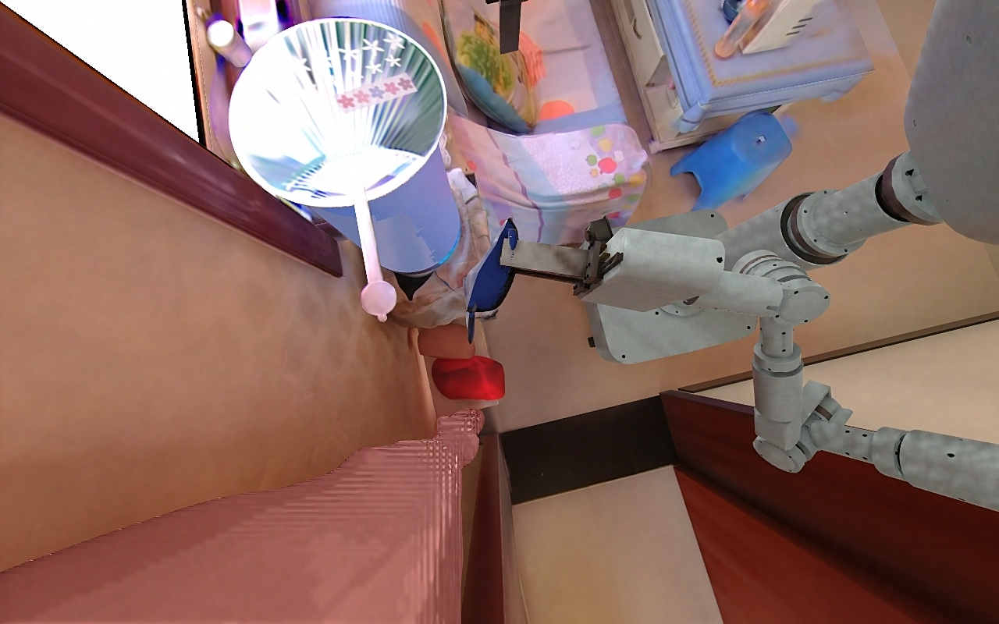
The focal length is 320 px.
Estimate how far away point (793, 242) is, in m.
0.660
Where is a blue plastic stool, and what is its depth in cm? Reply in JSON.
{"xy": [719, 167], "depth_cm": 134.4}
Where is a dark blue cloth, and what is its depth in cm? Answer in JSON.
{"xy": [488, 288], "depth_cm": 33.8}
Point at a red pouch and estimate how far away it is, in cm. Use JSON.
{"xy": [453, 382], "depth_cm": 92.3}
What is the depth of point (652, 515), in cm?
137.1
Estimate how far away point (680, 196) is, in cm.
156.6
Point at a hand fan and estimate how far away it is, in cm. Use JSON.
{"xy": [368, 123], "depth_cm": 40.1}
